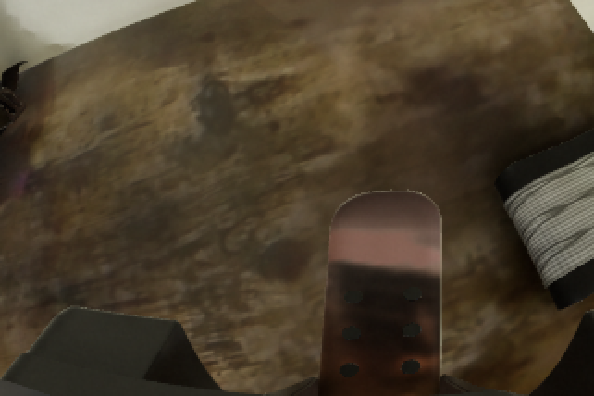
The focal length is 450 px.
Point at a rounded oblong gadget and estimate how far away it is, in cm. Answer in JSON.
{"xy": [369, 280], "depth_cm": 15.3}
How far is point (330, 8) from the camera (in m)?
0.328
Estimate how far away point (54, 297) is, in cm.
23.5
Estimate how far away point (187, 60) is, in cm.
30.9
